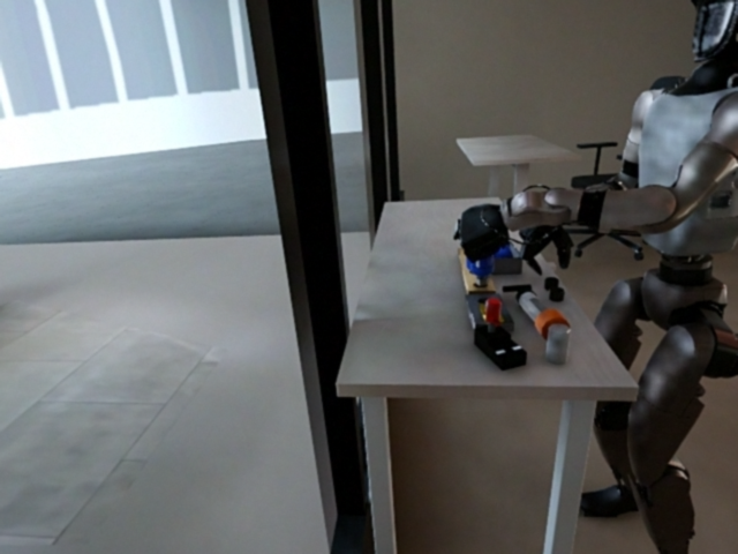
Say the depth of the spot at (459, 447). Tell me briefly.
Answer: Estimated at 153.6 cm.
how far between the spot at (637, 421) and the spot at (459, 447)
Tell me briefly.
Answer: 75.3 cm or so.
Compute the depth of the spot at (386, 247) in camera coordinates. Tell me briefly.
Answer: About 128.2 cm.
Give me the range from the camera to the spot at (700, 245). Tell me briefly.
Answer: Looks like 80.7 cm.
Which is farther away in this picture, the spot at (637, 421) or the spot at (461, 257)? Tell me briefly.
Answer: The spot at (461, 257), I'd say.
